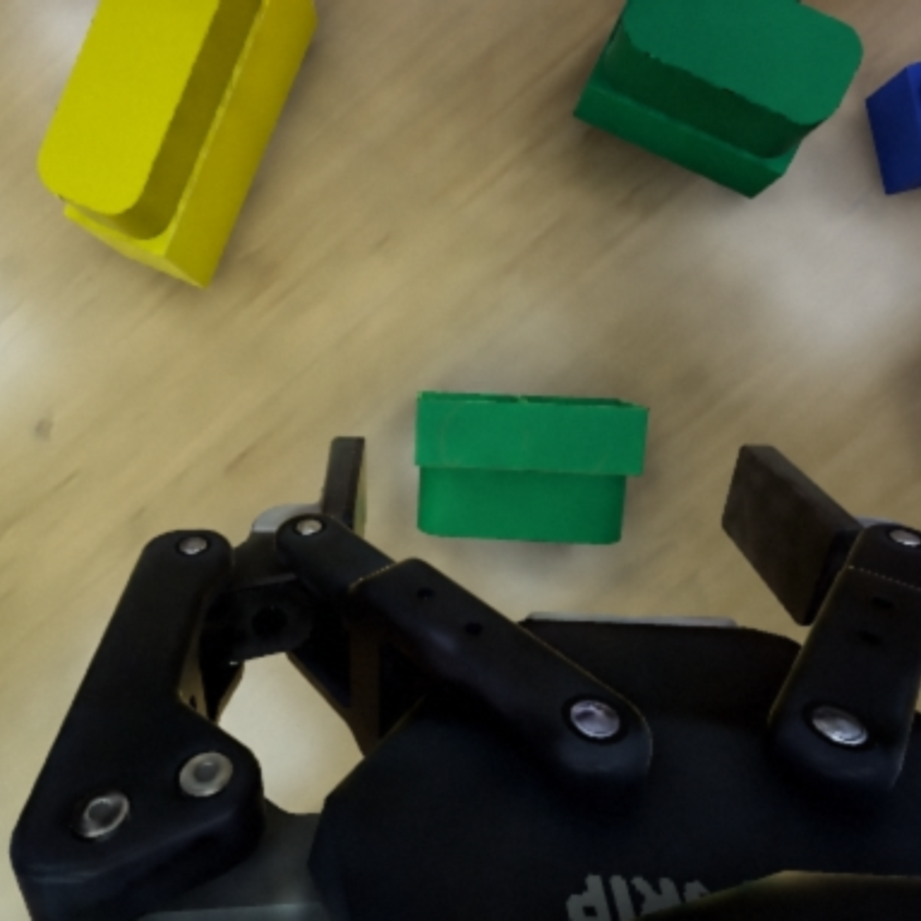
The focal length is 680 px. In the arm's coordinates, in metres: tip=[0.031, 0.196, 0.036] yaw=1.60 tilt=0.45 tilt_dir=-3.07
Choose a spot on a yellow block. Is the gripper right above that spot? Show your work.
Yellow block: pixel (142, 73)
Going straight down, the gripper lands at: (528, 457)
Gap right in the image ≈ -0.098 m
Gap up in the image ≈ 0.092 m
Image right, in the arm's axes = (cos(yaw), sin(yaw)) = (cos(1.60), sin(1.60)) = (-0.029, 1.000)
Image up, in the arm's axes = (-sin(yaw), cos(yaw)) = (-1.000, -0.029)
Move = gap right × image right + gap up × image up = -0.098 × (-0.029, 1.000) + 0.092 × (-1.000, -0.029) = (-0.089, -0.101) m
Goal = tip + move = (0.031, 0.196) + (-0.089, -0.101) = (-0.058, 0.095) m
Distance to move = √((-0.089)² + (-0.101)²) = 0.135 m
Lined up (within 0.02 m)? 0.135 ≥ 0.02, so no
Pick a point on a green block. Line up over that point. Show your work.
Green block: pixel (737, 87)
Going straight down, the gripper lands at: (528, 457)
Gap right in the image ≈ 0.051 m
Gap up in the image ≈ 0.097 m
Image right, in the arm's axes = (cos(yaw), sin(yaw)) = (cos(1.60), sin(1.60)) = (-0.029, 1.000)
Image up, in the arm's axes = (-sin(yaw), cos(yaw)) = (-1.000, -0.029)
Move = gap right × image right + gap up × image up = 0.051 × (-0.029, 1.000) + 0.097 × (-1.000, -0.029) = (-0.098, 0.048) m
Goal = tip + move = (0.031, 0.196) + (-0.098, 0.048) = (-0.067, 0.244) m
Distance to move = √((-0.098)² + 0.048²) = 0.109 m
Already lined up (within 0.02 m)? 0.109 ≥ 0.02, so no
